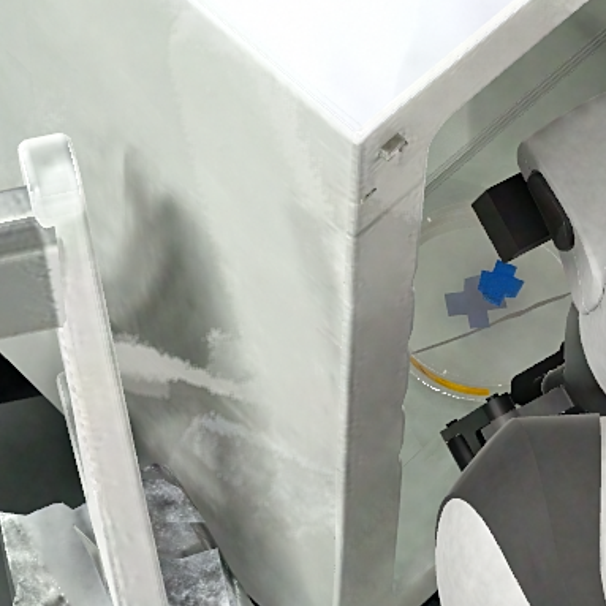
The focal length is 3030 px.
The spot at (x=306, y=176) — depth? In meters, please. Tell me briefly.
0.942 m from the camera.
The spot at (x=87, y=571) — depth? In meters, please. Tell me briefly.
1.226 m from the camera.
The spot at (x=342, y=372) — depth? In meters, please. Tell me briefly.
1.027 m from the camera.
The spot at (x=59, y=196) — depth? In meters, please. Tell me briefly.
0.987 m from the camera.
